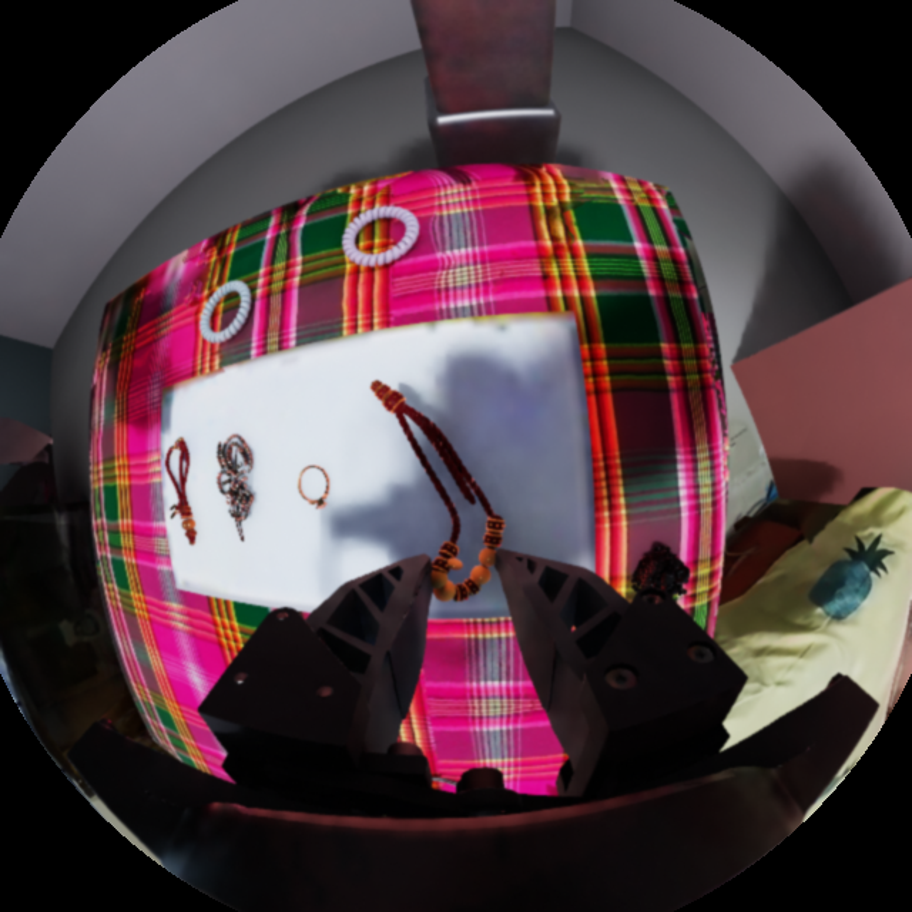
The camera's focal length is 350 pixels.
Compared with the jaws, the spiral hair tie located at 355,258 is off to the left.
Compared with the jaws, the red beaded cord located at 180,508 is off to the left.
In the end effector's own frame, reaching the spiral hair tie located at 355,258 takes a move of 7.0 cm to the left, 15.5 cm up and 10.8 cm forward.
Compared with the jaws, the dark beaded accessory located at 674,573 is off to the right.
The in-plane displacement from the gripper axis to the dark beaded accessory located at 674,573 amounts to 11.4 cm to the right and 2.8 cm down.
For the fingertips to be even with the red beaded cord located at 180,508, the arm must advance 5.9 cm.
